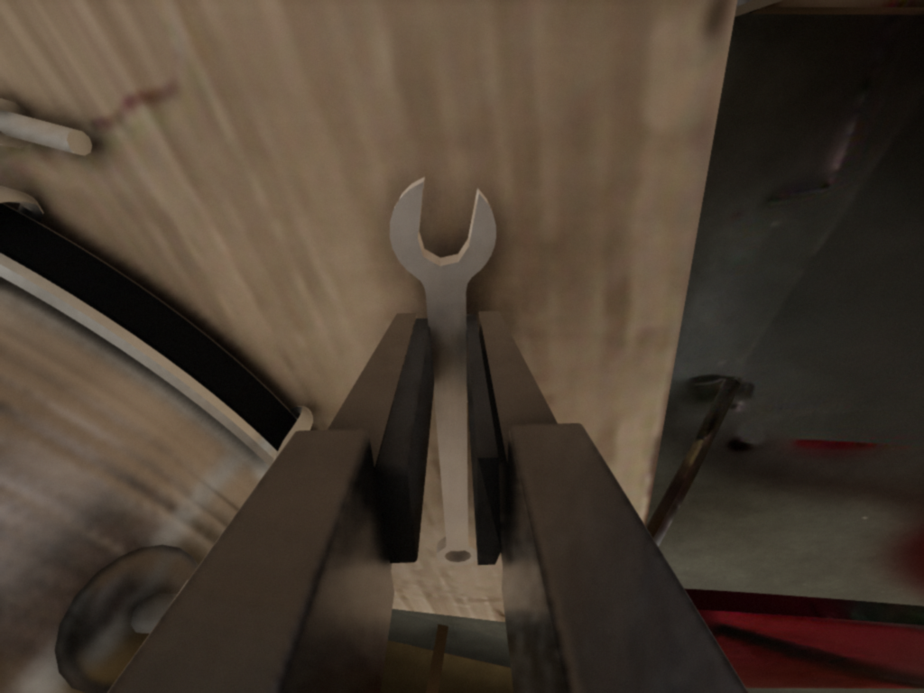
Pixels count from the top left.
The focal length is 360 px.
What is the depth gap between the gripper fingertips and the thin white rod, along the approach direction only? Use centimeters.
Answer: The forward distance from the fingertips along the approach axis to the thin white rod is 1.6 centimetres.
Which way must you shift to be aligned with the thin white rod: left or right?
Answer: The thin white rod is positioned to the gripper's left.
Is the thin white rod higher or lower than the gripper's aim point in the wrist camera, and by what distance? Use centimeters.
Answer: The TCP, moving up or down in the tool frame to center on the thin white rod, needs to go 4.1 centimetres up.
